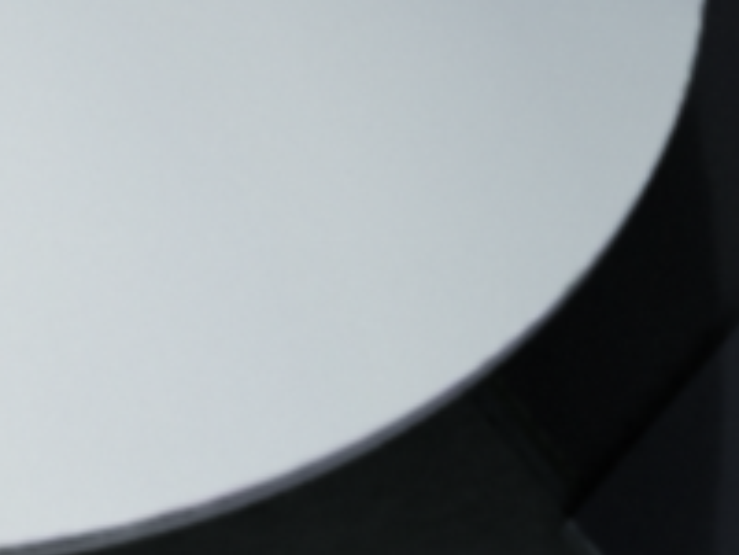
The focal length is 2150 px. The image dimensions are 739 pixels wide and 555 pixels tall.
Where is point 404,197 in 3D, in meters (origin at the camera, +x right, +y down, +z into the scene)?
(0.016, -0.036, 0.991)

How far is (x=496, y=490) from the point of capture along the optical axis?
183.8cm

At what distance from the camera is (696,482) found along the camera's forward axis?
5.472 ft

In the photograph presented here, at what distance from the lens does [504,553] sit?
70.89 inches

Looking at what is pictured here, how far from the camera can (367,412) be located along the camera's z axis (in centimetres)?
91.0

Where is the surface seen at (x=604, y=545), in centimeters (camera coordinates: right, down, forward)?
(19.4, 22.2, 178.4)

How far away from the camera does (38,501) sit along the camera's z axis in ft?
2.746

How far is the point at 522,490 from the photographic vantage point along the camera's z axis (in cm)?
184.6

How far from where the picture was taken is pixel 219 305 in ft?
3.027

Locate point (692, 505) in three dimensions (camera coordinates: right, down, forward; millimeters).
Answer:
(251, 177, 1681)

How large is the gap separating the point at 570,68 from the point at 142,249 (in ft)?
0.862

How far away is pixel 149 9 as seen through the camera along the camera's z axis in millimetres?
1018

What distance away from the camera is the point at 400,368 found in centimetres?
93.0
